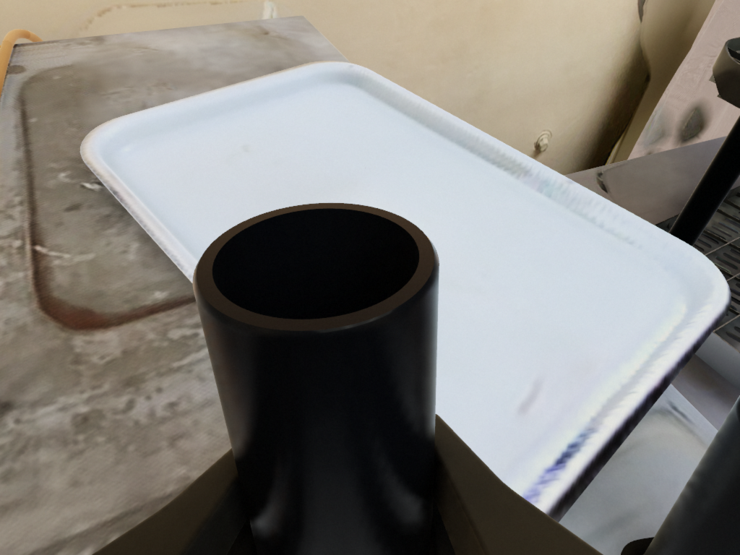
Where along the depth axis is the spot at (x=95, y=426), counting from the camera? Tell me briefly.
About 21.8 cm from the camera.

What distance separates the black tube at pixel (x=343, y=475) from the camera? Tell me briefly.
Looks like 6.5 cm.

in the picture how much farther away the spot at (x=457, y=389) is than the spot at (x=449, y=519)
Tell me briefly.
Depth difference is 16.3 cm.

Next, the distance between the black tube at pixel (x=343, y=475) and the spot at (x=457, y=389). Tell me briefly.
It's about 17.9 cm.

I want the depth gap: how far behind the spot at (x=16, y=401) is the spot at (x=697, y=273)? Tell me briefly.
My estimate is 7.1 cm.

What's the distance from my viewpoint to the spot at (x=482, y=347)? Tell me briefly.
About 25.5 cm.

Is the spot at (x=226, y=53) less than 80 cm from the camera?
yes

